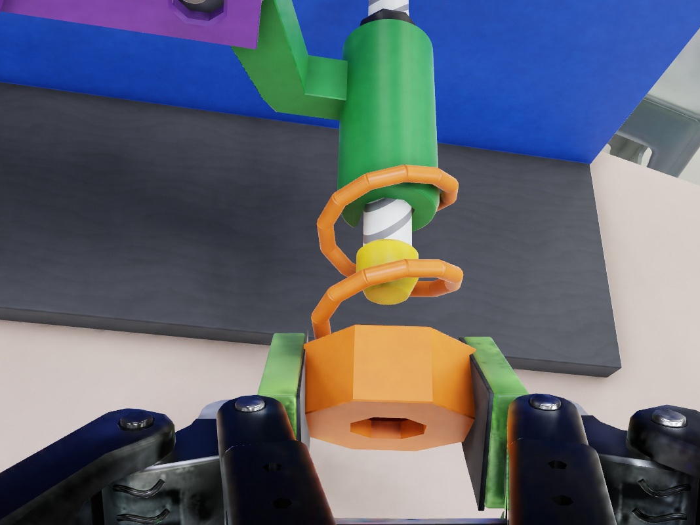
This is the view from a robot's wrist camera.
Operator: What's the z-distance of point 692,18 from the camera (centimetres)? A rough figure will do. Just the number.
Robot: 29
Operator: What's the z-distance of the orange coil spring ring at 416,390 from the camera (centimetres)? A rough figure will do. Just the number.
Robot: 14
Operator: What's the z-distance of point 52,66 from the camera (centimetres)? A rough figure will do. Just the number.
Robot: 32
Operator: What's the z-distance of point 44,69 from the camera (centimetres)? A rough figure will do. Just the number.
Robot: 32
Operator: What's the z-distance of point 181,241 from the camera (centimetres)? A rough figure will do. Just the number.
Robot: 31
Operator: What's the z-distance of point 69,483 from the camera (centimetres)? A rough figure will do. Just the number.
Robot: 10
